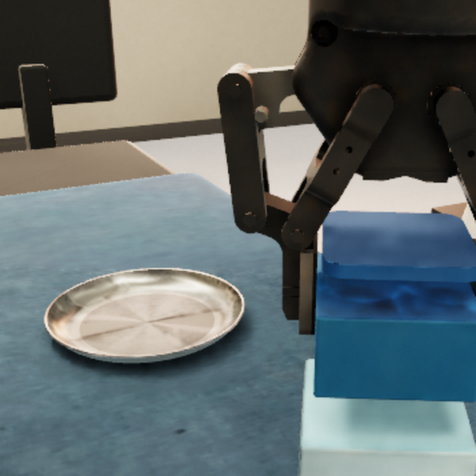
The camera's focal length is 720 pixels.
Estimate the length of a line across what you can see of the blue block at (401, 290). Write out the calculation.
True size: about 7.9 cm
Edge pixels: (398, 399), (404, 212)
Size in pixels = sqrt((404 - 398)^2 + (399 - 212)^2) = 187 px
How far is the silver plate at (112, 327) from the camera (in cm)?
49.7
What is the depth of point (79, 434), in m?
0.392
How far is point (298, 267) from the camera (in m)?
0.281
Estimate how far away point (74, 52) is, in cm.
168.5
